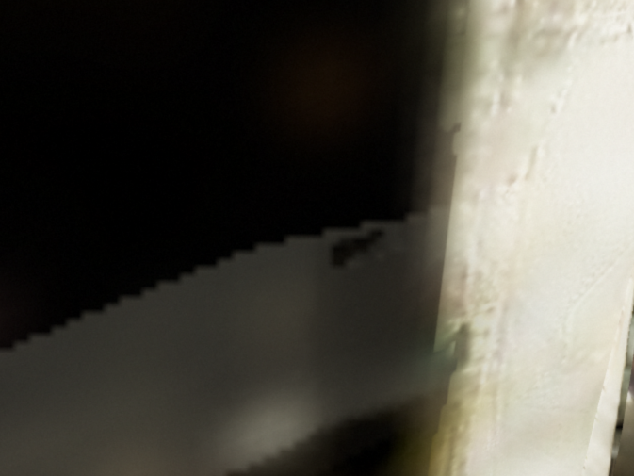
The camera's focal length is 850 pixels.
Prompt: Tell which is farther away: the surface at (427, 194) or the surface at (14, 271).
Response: The surface at (427, 194), by depth.

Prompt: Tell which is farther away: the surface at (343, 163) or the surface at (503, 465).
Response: The surface at (503, 465), by depth.

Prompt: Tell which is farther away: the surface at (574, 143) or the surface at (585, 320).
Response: The surface at (585, 320), by depth.

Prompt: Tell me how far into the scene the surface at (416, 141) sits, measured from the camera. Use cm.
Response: 68.2 cm from the camera.

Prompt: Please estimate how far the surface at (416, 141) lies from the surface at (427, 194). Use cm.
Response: 5.6 cm

